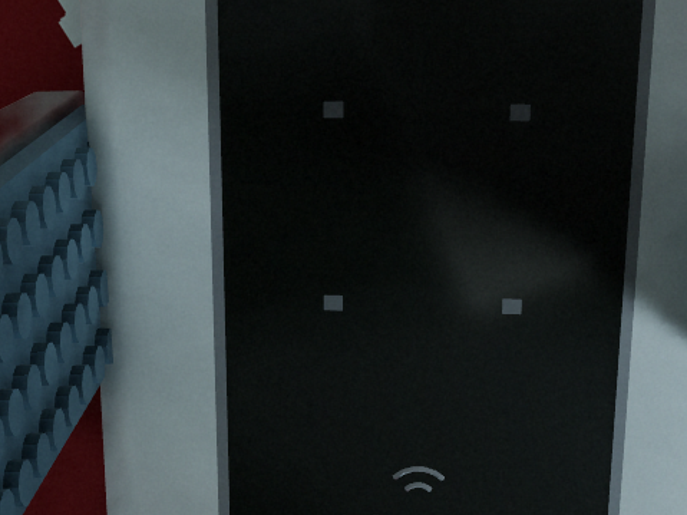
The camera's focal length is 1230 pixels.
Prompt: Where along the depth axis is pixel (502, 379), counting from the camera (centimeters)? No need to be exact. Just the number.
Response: 10

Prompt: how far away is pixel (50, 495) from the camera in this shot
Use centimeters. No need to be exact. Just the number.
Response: 16

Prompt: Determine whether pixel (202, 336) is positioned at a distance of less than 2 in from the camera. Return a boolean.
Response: false

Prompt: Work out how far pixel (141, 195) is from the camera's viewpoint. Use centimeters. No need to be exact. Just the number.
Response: 10

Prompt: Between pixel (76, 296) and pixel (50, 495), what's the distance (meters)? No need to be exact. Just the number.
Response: 0.07

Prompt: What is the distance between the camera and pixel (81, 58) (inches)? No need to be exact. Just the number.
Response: 6

